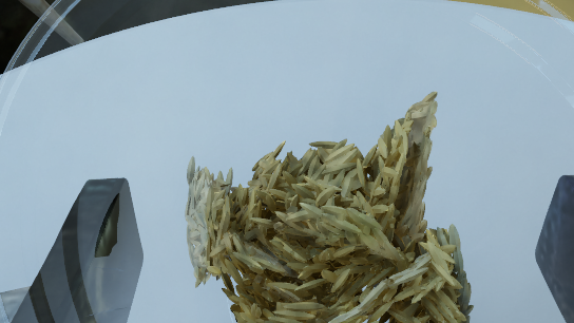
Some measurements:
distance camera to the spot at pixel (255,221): 11.5 centimeters.
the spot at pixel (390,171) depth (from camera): 11.8 centimeters.
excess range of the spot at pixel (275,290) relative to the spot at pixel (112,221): 2.4 centimeters.
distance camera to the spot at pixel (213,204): 12.4 centimeters.
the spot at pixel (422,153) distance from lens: 12.1 centimeters.
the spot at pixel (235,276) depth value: 11.8 centimeters.
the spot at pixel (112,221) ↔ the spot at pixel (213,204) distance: 3.5 centimeters.
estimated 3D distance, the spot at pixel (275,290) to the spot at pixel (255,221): 1.5 centimeters.
